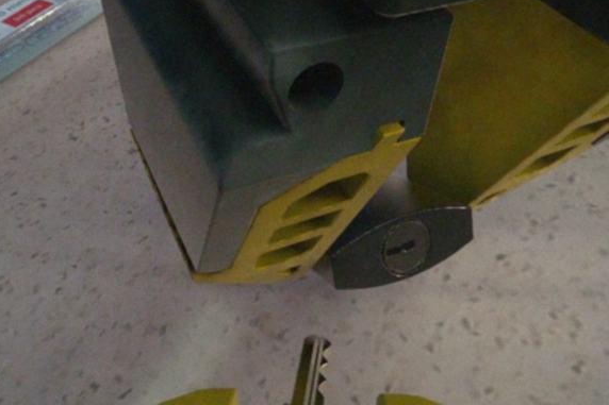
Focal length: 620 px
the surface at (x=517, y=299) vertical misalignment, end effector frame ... Down 3.0 cm.
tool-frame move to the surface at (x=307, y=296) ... Right 0.3 cm, then down 3.6 cm, then forward 8.8 cm.
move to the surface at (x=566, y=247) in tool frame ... Right 8.0 cm, then down 2.1 cm, then forward 9.4 cm.
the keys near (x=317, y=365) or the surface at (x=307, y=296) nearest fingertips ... The keys near (x=317, y=365).
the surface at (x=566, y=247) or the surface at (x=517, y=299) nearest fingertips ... The surface at (x=517, y=299).
